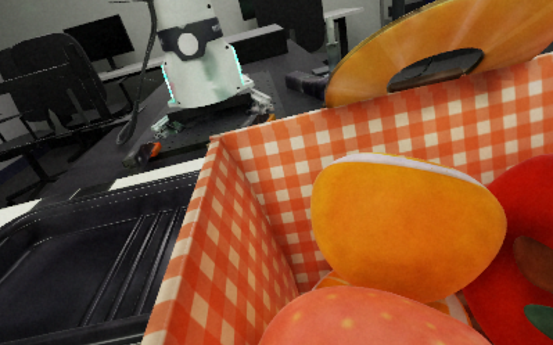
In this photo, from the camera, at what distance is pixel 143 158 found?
0.44 metres

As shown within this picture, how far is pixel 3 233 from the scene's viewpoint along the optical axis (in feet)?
0.79

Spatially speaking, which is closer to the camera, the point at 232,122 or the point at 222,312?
the point at 222,312

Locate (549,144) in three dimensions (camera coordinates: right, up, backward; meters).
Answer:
(0.111, 0.012, -0.119)

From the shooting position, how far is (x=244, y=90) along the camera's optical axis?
56.6cm

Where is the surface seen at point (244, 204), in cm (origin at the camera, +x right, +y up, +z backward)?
(-1.2, -1.1, -10.4)

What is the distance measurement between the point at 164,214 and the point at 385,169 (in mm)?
228

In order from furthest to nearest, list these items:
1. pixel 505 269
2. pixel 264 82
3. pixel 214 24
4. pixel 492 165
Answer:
pixel 264 82
pixel 214 24
pixel 492 165
pixel 505 269

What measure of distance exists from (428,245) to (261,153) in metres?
0.07

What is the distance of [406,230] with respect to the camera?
0.230ft

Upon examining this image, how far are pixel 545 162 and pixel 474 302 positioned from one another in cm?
5.0

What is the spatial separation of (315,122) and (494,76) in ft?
0.23

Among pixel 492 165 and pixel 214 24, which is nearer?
pixel 492 165

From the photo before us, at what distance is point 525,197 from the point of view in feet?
0.28

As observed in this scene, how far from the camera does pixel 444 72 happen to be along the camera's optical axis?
111 mm

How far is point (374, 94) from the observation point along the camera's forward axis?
0.11m

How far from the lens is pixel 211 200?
81 millimetres
